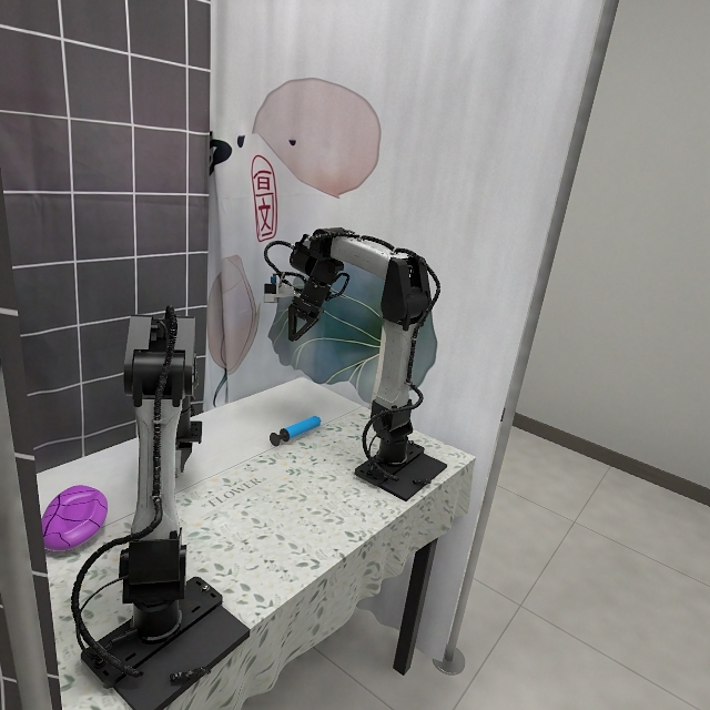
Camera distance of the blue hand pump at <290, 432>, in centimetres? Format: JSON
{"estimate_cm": 133}

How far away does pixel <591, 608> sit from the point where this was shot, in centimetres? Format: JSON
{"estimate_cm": 195}

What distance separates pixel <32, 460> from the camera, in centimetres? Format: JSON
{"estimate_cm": 45}

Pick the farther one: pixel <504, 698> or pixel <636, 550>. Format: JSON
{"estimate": "pixel <636, 550>"}

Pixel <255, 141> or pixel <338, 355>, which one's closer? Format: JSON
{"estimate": "pixel <255, 141>"}

